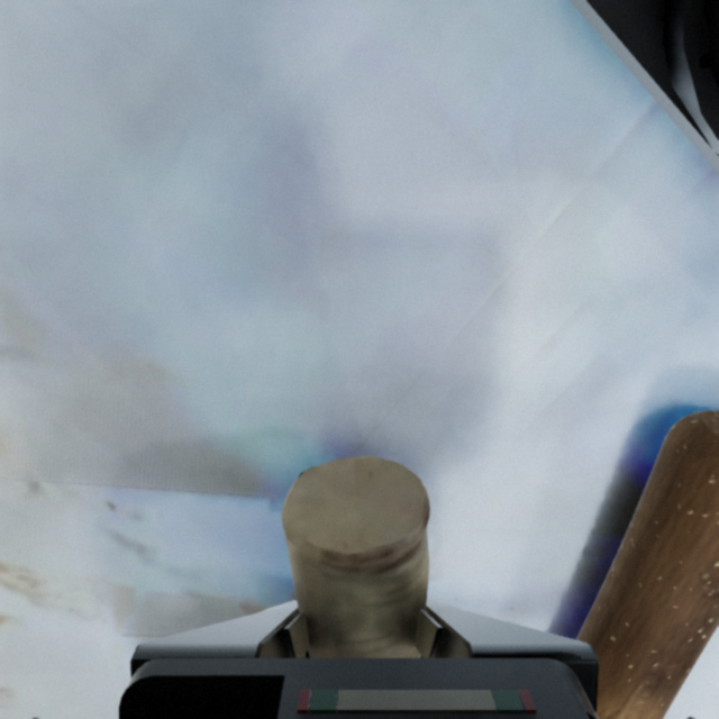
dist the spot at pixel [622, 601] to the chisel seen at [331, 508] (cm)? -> 8.2 centimetres
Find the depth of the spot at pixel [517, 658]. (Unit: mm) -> 120 millimetres
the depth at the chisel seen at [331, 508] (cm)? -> 15.3 centimetres
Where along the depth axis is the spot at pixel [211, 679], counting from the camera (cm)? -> 11.5 centimetres
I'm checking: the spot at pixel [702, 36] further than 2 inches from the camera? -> yes
